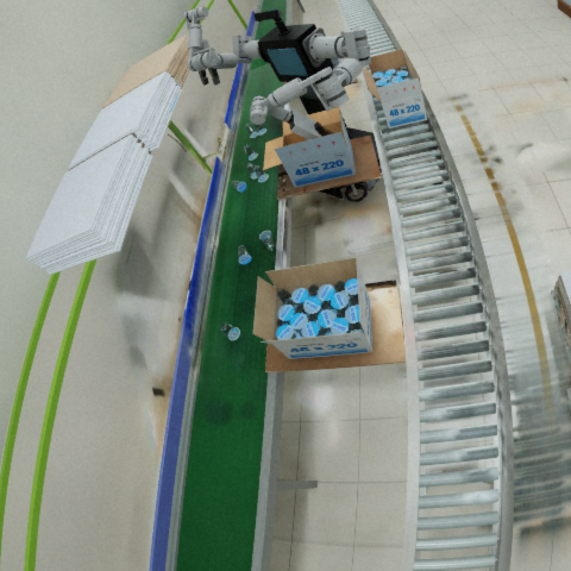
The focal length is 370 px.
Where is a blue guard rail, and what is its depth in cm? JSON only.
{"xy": [161, 534], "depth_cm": 119.1}
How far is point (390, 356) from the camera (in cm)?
118.3
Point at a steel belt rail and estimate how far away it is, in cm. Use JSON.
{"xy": [262, 522], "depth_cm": 110.0}
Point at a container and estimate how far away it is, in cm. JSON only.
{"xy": [328, 292], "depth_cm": 119.8}
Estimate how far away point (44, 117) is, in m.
1.60
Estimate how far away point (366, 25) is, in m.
2.36
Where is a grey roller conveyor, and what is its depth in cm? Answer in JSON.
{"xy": [476, 259], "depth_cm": 117.6}
